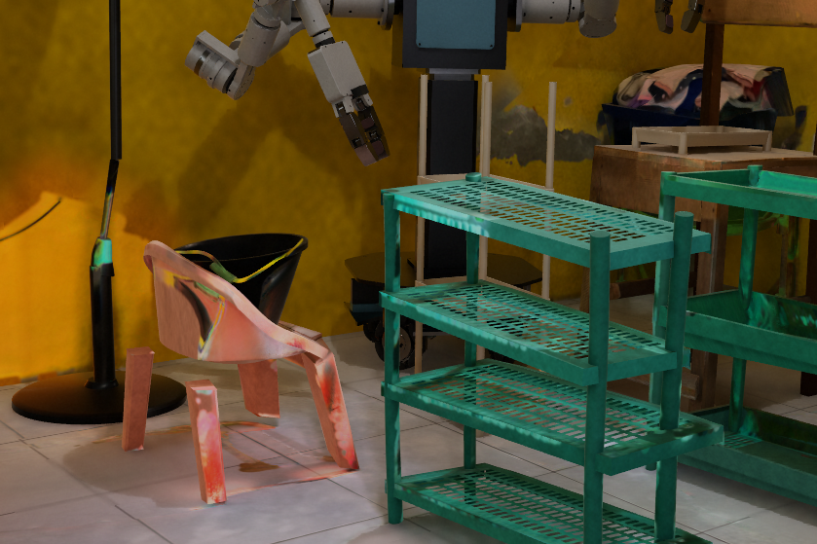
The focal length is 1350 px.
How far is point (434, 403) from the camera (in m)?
2.343
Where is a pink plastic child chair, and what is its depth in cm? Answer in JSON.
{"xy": [226, 323], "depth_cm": 262.2}
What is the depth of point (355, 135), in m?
3.092
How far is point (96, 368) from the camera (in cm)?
321.8
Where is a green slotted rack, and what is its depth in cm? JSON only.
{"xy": [599, 252], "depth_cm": 196.4}
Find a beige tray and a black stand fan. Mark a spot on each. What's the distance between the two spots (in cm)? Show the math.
Beige tray: pixel (668, 133), depth ≈ 330.6 cm
Black stand fan: pixel (79, 391), depth ≈ 320.0 cm
Gap across the image ≈ 154.0 cm
Depth gap = 330.6 - 320.0 = 10.6 cm
Straight-line distance = sqrt(gap across the image^2 + depth gap^2) = sqrt(154.0^2 + 10.6^2) = 154.4 cm
